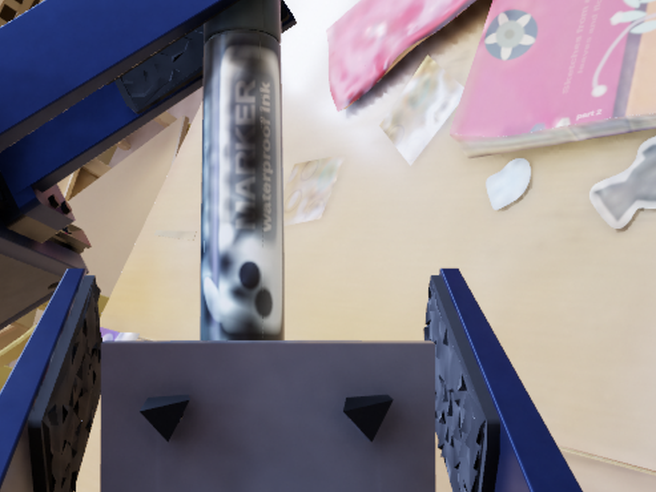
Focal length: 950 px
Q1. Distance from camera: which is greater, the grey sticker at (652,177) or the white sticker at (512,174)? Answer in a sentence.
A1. Of the grey sticker at (652,177) and the white sticker at (512,174), the camera is farther from the white sticker.

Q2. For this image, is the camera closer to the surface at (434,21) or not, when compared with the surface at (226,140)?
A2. Nope.

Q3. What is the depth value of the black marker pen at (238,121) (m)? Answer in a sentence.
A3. The black marker pen at (238,121) sits 0.230 m from the camera.

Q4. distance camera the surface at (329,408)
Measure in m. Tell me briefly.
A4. The surface at (329,408) is at a depth of 0.077 m.

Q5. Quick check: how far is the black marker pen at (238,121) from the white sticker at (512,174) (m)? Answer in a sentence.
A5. The distance of the black marker pen at (238,121) from the white sticker at (512,174) is about 0.420 m.

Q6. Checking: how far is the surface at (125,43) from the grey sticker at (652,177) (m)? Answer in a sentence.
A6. distance from the surface at (125,43) to the grey sticker at (652,177) is roughly 0.388 m

